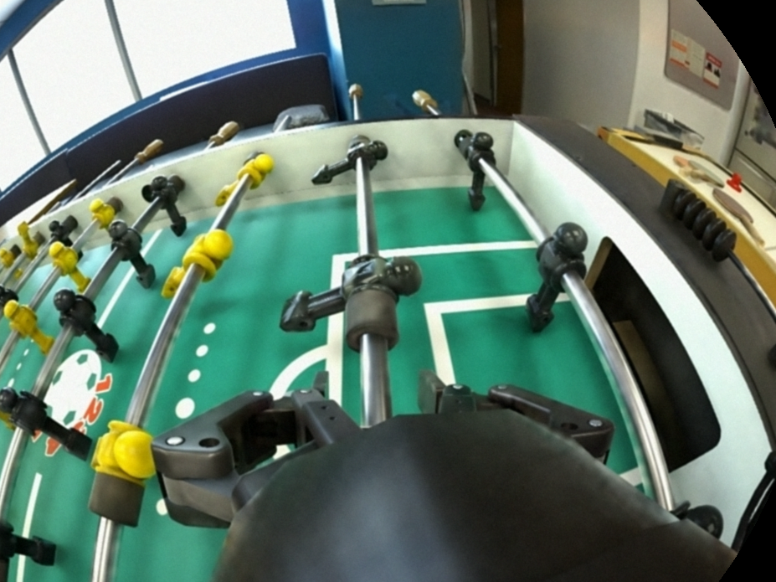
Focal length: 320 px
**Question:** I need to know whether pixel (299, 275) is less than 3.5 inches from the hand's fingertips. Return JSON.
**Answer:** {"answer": false}

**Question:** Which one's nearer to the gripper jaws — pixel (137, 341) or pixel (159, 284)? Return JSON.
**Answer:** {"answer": "pixel (137, 341)"}

